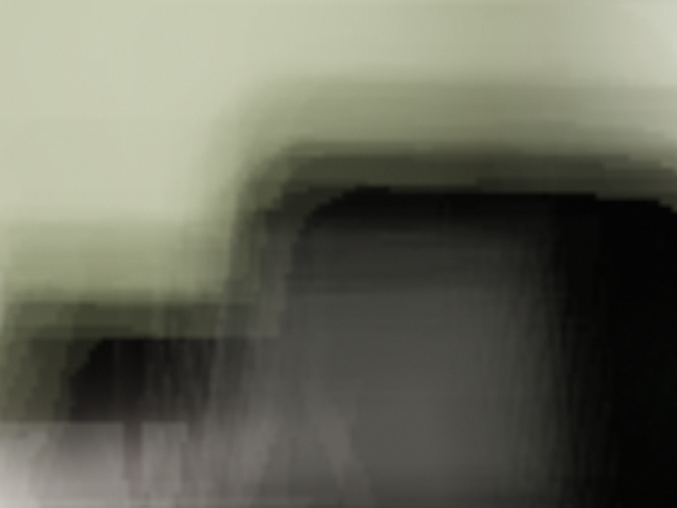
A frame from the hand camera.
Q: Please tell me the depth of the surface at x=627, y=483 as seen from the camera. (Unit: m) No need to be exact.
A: 0.02 m
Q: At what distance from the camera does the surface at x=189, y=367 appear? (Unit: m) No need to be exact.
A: 0.02 m
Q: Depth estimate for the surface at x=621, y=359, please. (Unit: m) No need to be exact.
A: 0.02 m
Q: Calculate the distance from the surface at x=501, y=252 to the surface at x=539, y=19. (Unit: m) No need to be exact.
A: 0.01 m
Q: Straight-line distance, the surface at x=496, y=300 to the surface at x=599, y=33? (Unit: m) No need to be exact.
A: 0.01 m
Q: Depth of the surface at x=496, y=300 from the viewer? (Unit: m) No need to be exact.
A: 0.02 m
